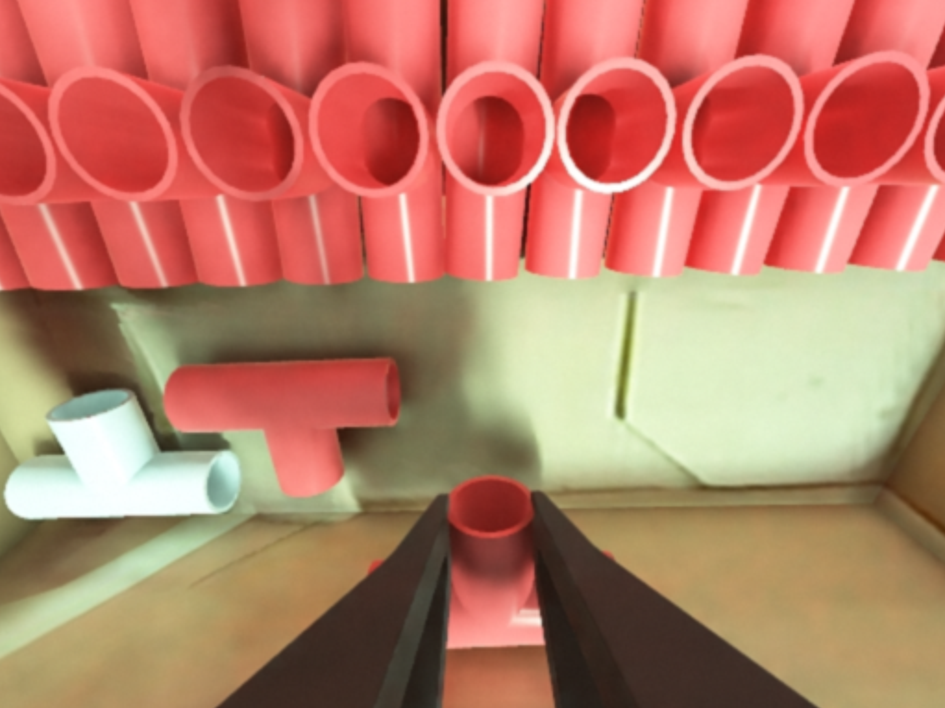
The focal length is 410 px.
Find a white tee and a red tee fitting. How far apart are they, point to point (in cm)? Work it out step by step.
White tee: at (113, 481), depth ≈ 14.8 cm
Red tee fitting: at (276, 390), depth ≈ 13.4 cm
Gap across the image ≈ 7.3 cm
Depth gap = 14.8 - 13.4 = 1.4 cm
Total distance = sqrt(gap across the image^2 + depth gap^2) = sqrt(7.3^2 + 1.4^2) = 7.4 cm
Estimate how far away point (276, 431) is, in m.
0.139
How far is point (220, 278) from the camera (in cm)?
11.6
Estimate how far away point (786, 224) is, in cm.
11.9
